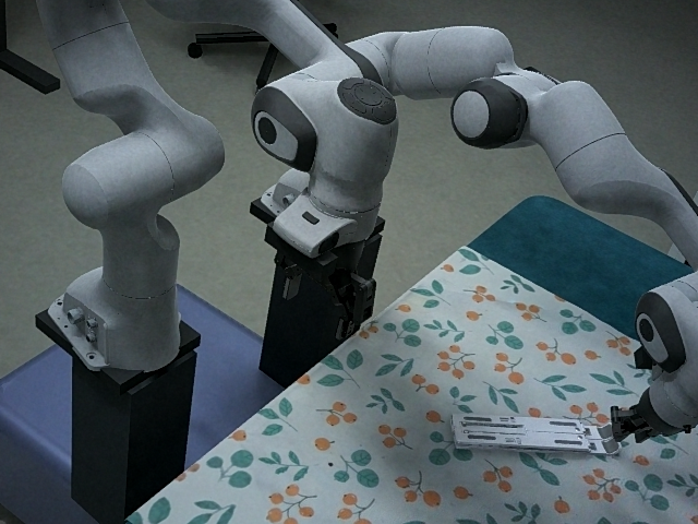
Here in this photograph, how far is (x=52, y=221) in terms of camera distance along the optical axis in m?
3.02

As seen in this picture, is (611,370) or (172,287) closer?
(172,287)

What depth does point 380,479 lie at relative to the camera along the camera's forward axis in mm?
1537

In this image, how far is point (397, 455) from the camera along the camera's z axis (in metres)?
1.58

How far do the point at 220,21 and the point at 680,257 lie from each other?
2.02 metres

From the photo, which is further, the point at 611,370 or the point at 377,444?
the point at 611,370

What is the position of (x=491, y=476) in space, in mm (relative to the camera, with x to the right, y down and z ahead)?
(218, 329, 1580)

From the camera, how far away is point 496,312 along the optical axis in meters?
1.89

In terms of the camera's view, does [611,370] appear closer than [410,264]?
Yes

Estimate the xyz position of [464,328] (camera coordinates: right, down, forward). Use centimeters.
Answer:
(20.5, 11.8, 183.9)

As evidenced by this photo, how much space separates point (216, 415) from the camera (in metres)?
2.09

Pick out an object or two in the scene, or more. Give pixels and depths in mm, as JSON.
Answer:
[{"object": "white stand", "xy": [472, 428], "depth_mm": 1628}]

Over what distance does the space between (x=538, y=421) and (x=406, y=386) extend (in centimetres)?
22.0

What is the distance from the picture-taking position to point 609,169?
141.0 cm

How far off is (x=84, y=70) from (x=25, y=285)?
1.56 meters

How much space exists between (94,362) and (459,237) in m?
1.90

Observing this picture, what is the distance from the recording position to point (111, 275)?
150.9 cm

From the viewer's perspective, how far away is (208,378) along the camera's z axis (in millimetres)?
2169
